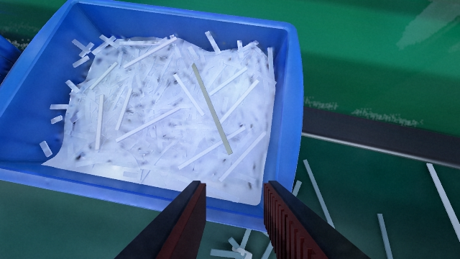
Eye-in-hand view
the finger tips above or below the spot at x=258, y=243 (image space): above
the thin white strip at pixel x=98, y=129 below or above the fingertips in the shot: above
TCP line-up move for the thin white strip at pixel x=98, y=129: 0.128 m left, then 0.041 m up
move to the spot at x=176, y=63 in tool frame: 0.063 m left, then 0.115 m up, then 0.098 m forward
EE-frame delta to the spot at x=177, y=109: 0.056 m left, then 0.061 m up, then 0.081 m forward
